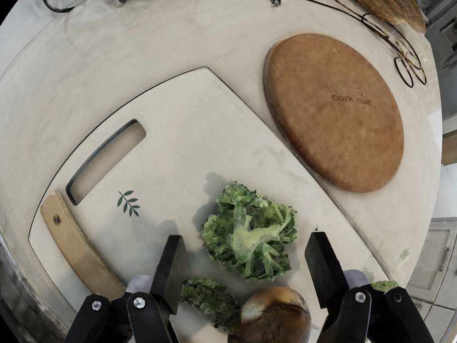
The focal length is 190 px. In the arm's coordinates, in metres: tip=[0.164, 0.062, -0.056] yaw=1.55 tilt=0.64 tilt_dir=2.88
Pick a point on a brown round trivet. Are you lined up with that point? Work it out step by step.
Brown round trivet: at (315, 72)
Spot straight below the gripper: (242, 235)
Gap right in the picture ~ 0.072 m
Gap up in the picture ~ 0.140 m
Picture right, in the arm's axes = (cos(yaw), sin(yaw)) = (cos(1.55), sin(1.55)) = (0.021, 1.000)
Picture up, in the arm's axes = (-sin(yaw), cos(yaw)) = (-1.000, 0.021)
Move = gap right * picture right + gap up * picture up = 0.072 * (0.021, 1.000) + 0.140 * (-1.000, 0.021) = (-0.138, 0.075) m
Goal = tip + move = (0.164, 0.062) + (-0.138, 0.075) = (0.026, 0.137) m
Distance to move = sqrt((-0.138)**2 + 0.075**2) = 0.157 m
Lined up (within 0.02 m)? 0.157 >= 0.02, so no
